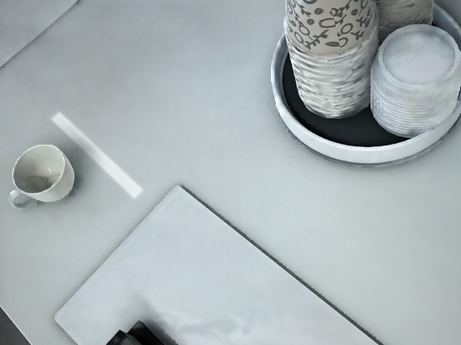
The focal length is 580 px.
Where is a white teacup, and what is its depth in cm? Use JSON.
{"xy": [48, 162], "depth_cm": 68.7}
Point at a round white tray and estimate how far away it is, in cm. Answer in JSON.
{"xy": [319, 138], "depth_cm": 61.6}
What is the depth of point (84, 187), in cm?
68.7
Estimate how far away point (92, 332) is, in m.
0.61
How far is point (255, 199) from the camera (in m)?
0.64
